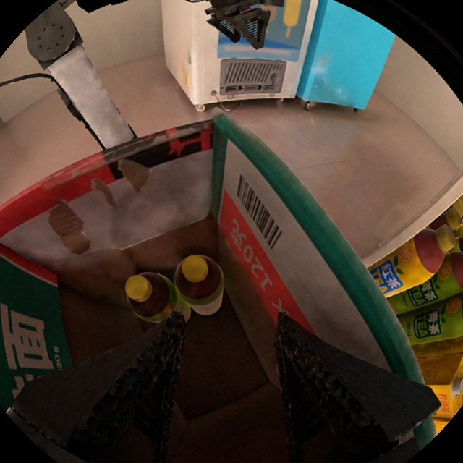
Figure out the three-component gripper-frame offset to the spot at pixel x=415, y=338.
Right 12.6 inches, then down 6.7 inches, then forward 2.6 inches
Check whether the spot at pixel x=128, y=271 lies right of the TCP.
No
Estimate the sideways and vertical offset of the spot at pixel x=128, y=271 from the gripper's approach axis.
Left 5.5 inches, then down 2.2 inches
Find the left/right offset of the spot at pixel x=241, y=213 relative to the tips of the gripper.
Right 0.3 inches
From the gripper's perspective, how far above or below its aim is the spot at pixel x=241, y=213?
Up 1.6 inches
